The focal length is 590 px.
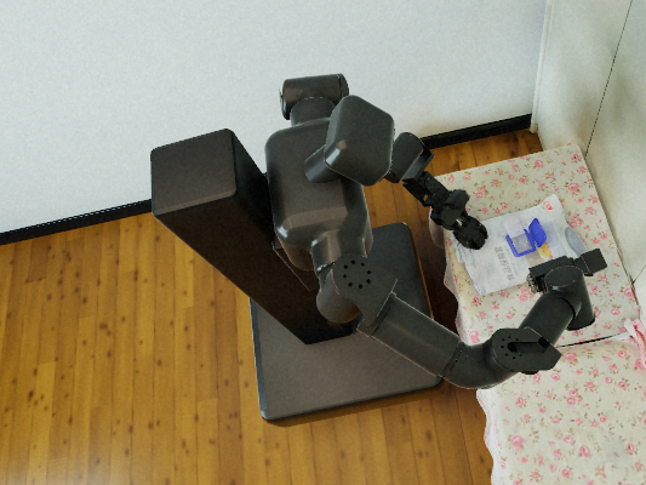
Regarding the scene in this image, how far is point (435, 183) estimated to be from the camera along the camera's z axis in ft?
4.890

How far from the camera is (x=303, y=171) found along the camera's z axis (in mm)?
1113

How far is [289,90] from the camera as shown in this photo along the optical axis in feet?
4.021

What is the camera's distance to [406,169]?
1.484m

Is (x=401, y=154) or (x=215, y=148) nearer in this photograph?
(x=215, y=148)

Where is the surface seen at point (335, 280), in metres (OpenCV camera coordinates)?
(0.021, 0.065, 0.997)

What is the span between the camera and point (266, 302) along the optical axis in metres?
1.494

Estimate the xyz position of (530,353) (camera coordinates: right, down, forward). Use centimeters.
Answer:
(36.4, 19.5, 102.1)

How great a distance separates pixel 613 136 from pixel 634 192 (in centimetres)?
15.6

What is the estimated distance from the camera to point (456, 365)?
1.023m

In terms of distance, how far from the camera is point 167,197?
1.046m

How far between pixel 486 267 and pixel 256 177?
2.468ft

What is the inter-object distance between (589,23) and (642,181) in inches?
16.83

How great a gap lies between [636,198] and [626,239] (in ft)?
0.572

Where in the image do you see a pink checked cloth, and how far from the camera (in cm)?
[640,329], 147.6 cm

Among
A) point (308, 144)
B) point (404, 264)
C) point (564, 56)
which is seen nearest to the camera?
point (308, 144)

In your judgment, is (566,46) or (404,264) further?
(404,264)

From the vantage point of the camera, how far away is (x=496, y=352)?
3.299 feet
